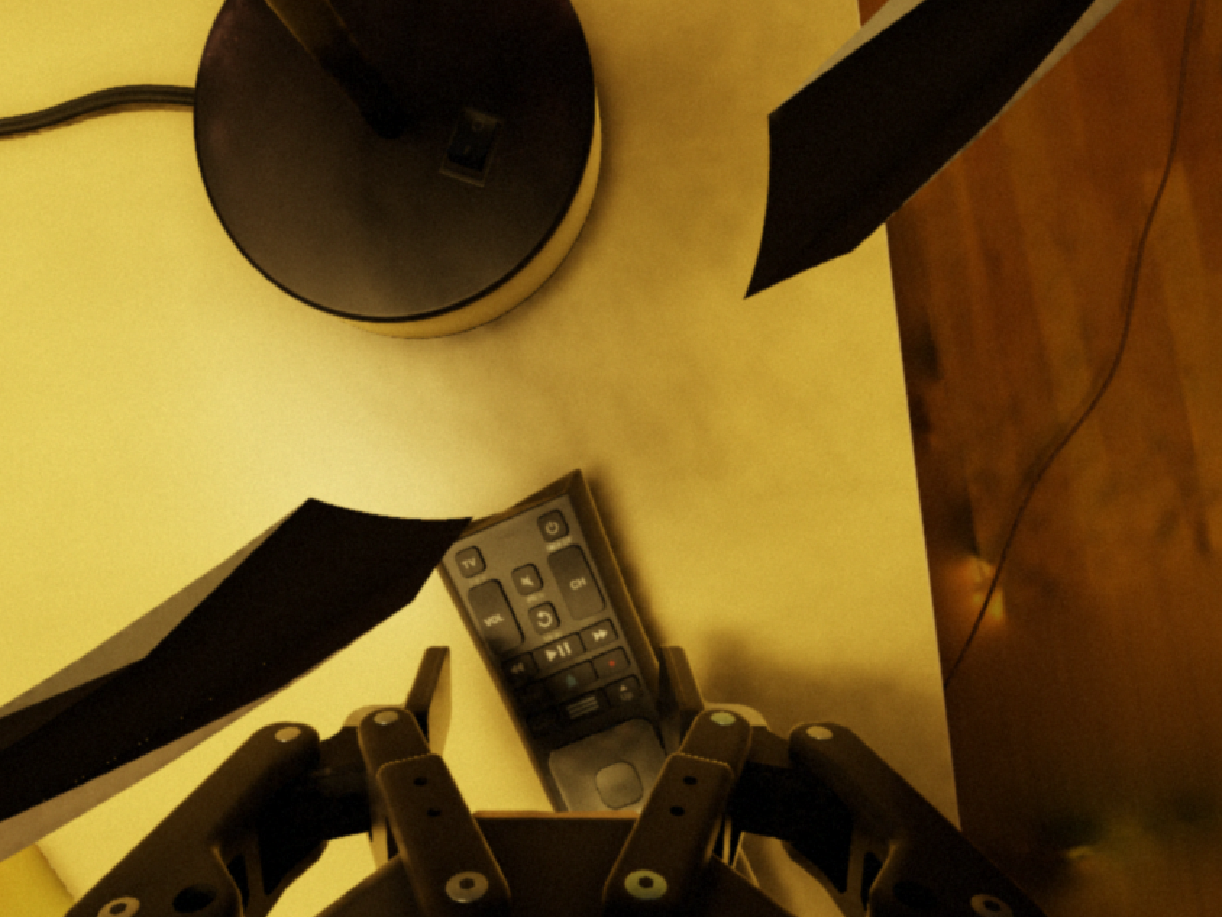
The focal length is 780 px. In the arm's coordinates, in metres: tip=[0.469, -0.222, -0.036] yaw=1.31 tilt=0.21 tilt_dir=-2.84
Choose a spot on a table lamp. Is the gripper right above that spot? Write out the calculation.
Table lamp: pixel (459, 197)
Spot straight below the gripper: (560, 660)
Error right in the picture ≈ -0.029 m
Error up in the picture ≈ 0.132 m
Picture right, in the arm's axes = (cos(yaw), sin(yaw)) = (cos(1.31), sin(1.31)) = (0.258, 0.966)
Picture up, in the arm's axes = (-sin(yaw), cos(yaw)) = (-0.966, 0.258)
Move = error right · picture right + error up · picture up = -0.029 · (0.258, 0.966) + 0.132 · (-0.966, 0.258) = (-0.135, 0.006) m
New position = tip + move = (0.469, -0.222) + (-0.135, 0.006) = (0.334, -0.216) m
Length of the move = √((-0.135)² + 0.006²) = 0.135 m
Lined up (within 0.02 m)? 0.135 ≥ 0.02, so no
